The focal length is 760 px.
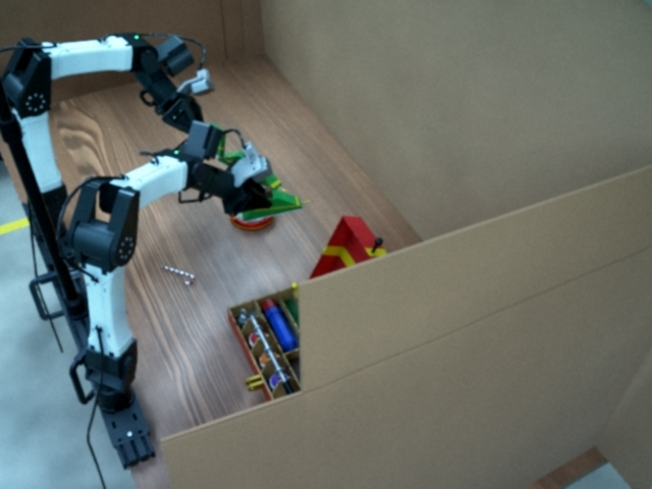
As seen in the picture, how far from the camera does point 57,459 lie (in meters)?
2.199

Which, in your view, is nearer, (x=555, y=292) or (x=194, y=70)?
(x=555, y=292)

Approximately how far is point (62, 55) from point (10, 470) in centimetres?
128.3

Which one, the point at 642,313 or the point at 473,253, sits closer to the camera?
the point at 473,253

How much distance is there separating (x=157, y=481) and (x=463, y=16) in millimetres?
1011

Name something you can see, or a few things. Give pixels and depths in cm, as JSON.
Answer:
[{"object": "blue tube", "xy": [278, 326], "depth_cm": 157.1}]

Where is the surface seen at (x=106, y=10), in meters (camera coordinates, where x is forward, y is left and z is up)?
(2.098, 0.604, 0.643)

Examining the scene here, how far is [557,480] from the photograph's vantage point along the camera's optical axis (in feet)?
4.515

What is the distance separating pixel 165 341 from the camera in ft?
5.190

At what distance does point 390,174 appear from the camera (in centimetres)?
186.5

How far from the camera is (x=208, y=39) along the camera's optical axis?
90.28 inches

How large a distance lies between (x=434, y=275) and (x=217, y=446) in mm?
280

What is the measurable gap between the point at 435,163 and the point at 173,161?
1.922 ft

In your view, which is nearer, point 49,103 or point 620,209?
point 620,209

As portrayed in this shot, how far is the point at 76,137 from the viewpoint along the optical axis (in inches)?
81.74

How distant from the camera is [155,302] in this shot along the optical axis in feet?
5.443

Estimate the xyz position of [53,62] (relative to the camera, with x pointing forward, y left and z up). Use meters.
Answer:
(1.471, 0.525, 0.351)

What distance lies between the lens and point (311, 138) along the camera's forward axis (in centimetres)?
209.4
